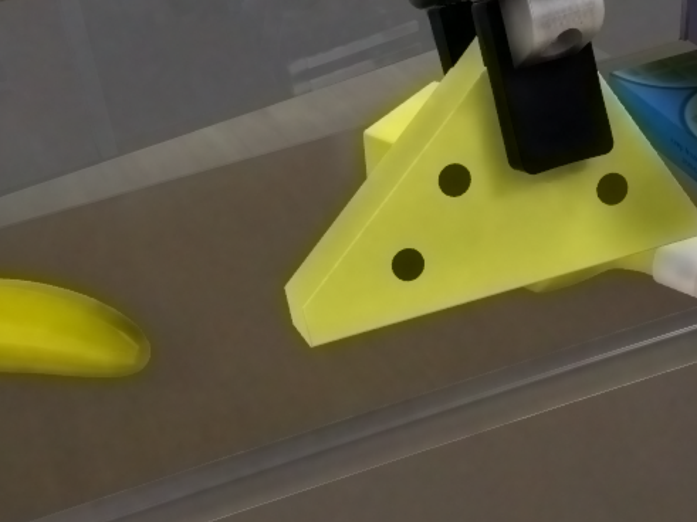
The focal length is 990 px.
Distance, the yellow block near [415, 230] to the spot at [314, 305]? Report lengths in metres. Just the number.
0.027
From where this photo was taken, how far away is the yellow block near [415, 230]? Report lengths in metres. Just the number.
0.212
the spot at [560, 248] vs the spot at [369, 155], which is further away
spot at [369, 155]
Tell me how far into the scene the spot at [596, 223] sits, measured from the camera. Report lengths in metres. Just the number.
0.223
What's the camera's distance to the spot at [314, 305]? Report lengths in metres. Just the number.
0.210
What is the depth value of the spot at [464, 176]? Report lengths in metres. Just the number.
0.212
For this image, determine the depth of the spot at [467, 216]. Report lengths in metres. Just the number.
0.215
